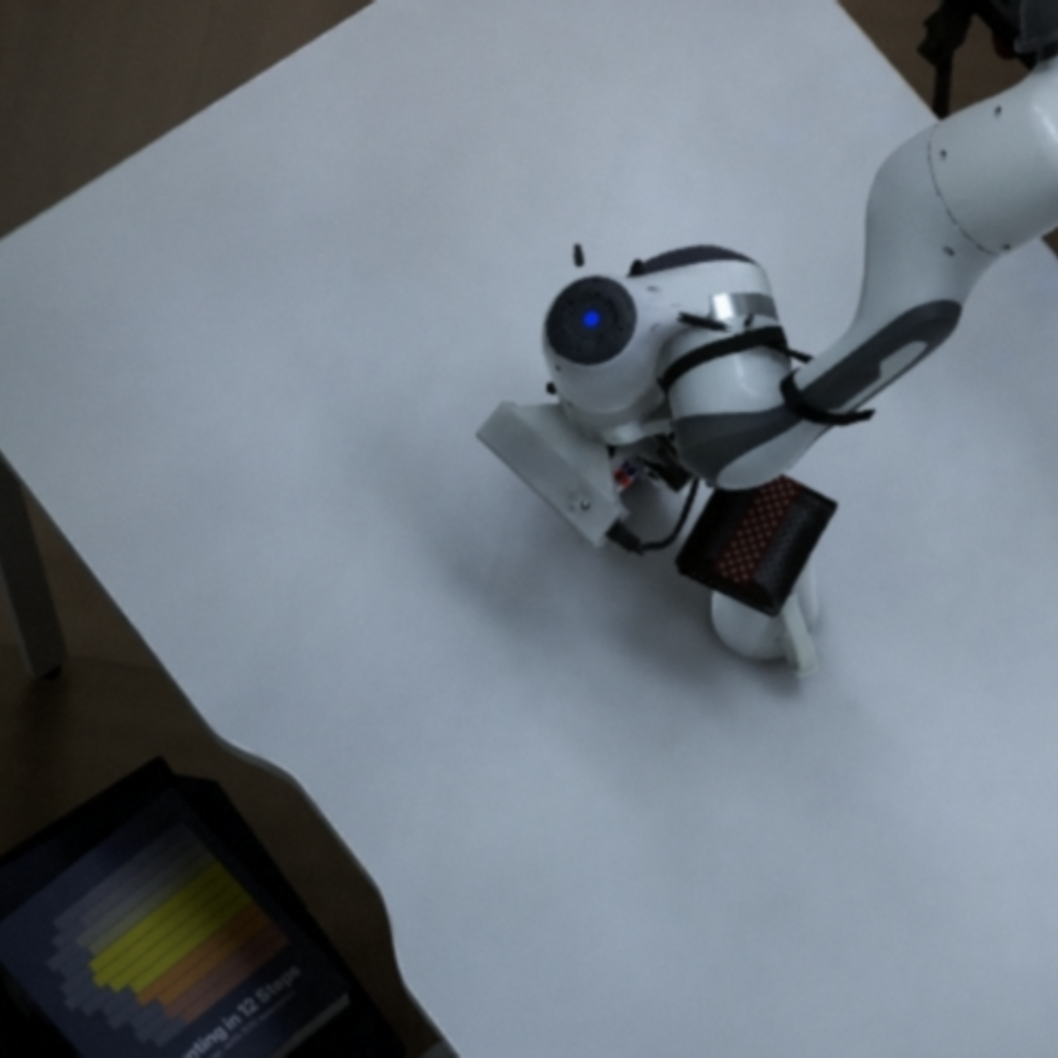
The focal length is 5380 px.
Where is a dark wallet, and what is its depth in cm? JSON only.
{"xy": [741, 560], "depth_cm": 415.8}
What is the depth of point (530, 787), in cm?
424.4
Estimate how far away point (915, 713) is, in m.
4.27
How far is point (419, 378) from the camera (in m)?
4.39
